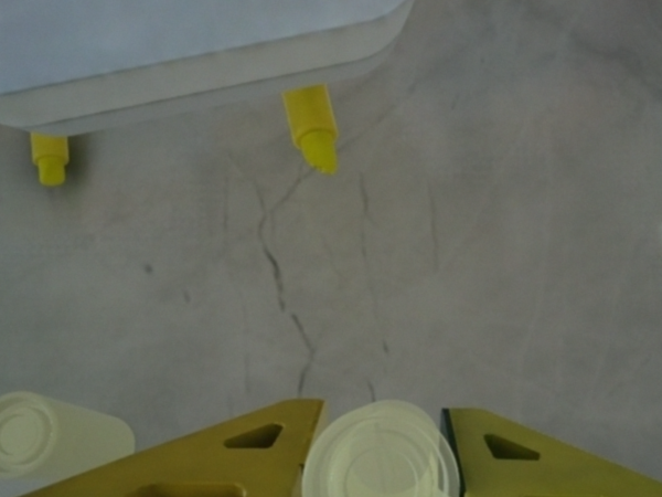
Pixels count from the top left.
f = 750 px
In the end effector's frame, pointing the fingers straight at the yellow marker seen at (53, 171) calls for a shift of 8.5 centimeters to the left and 1.2 centimeters down.
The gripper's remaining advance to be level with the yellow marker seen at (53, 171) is 9.5 centimeters.
